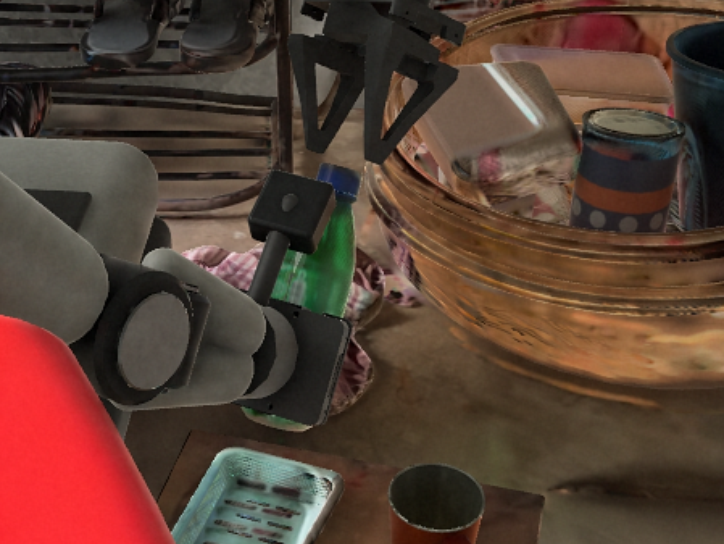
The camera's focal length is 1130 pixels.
The distance from the tin at 634,176 to the black sandal at 215,4 is 0.548 m.
The real-world distance between the woven basket at 528,312 and the point at 574,249 is approximately 0.086 m.
Of the metal shoe rack at 281,147 and the point at 661,381, the more distant from the viewpoint is the metal shoe rack at 281,147.
From where the picture was taken, the woven basket at 528,312 is about 1.023 m away.
Along the camera's viewing axis, the black sandal at 215,4 is 1.303 m out.
The distance from the metal shoe rack at 281,147 to the point at 634,99 is 0.413 m.
In this image, the depth of the point at 634,99 is roughly 1.184 m.
The tin at 634,176 sits 1.020 m from the camera.
